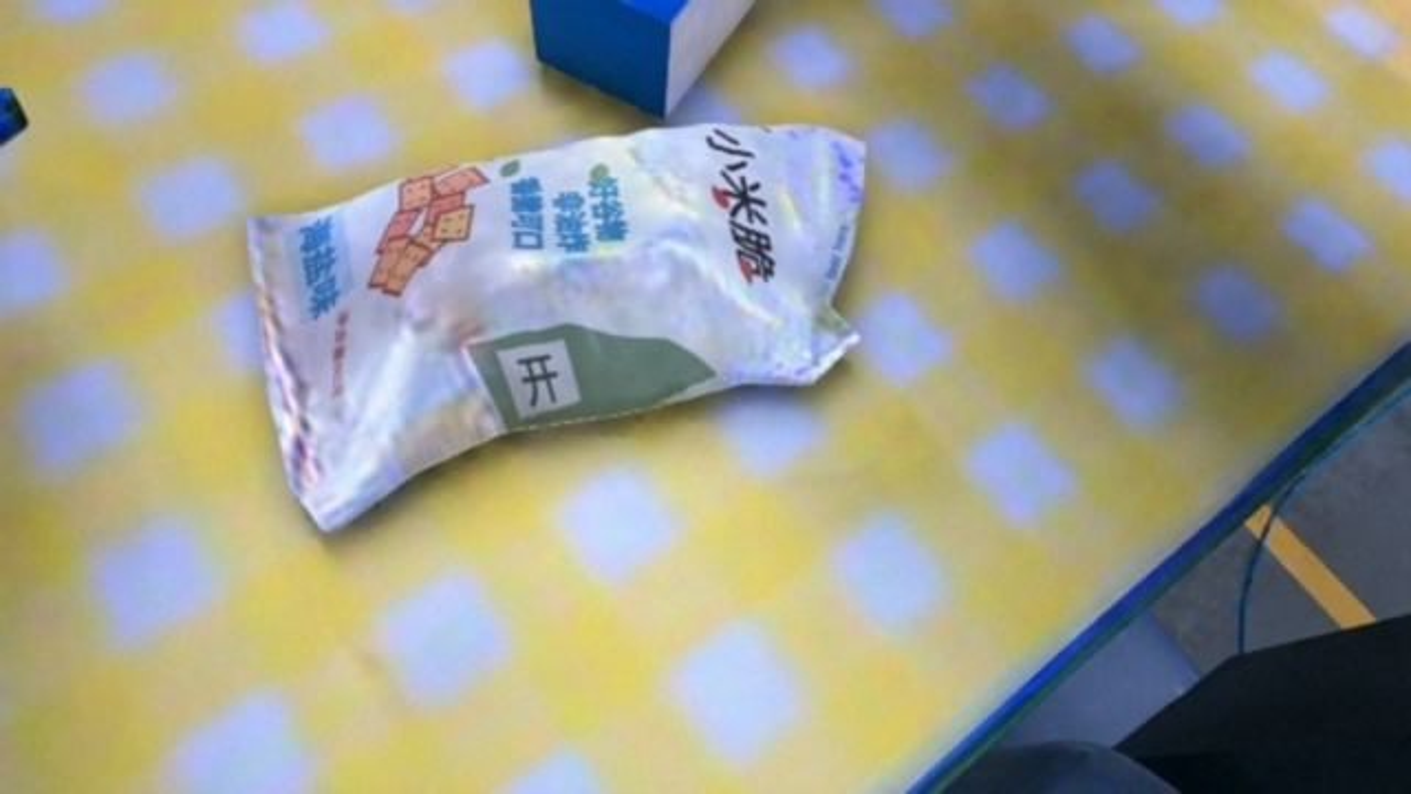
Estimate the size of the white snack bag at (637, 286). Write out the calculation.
Real size ≈ 17.6 cm
Edges: (267, 380), (854, 232)
Size in pixels = √((854 - 267)² + (380 - 232)²) = 605 px
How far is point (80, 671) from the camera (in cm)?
20.2
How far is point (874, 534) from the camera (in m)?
0.235
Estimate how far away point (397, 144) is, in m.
0.279
